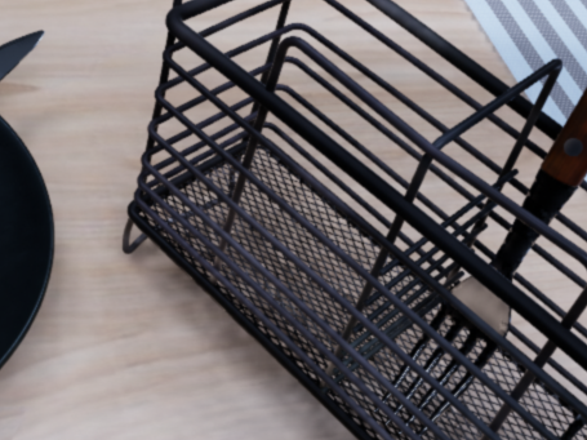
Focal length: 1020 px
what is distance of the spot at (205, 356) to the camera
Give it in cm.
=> Seen from the camera, the spot at (205, 356) lies at a depth of 39.9 cm.
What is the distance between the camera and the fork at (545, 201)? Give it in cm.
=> The estimated depth of the fork at (545, 201) from the camera is 33.8 cm.
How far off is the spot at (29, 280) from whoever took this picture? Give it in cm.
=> Along the camera's viewing axis, the spot at (29, 280) is 37.2 cm out.
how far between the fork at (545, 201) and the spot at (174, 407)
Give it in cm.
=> distance from the fork at (545, 201) to the spot at (174, 407) is roughly 15.3 cm
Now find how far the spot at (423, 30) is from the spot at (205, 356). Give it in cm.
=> The segment joining the spot at (205, 356) and the spot at (423, 30) has a length of 15.0 cm.
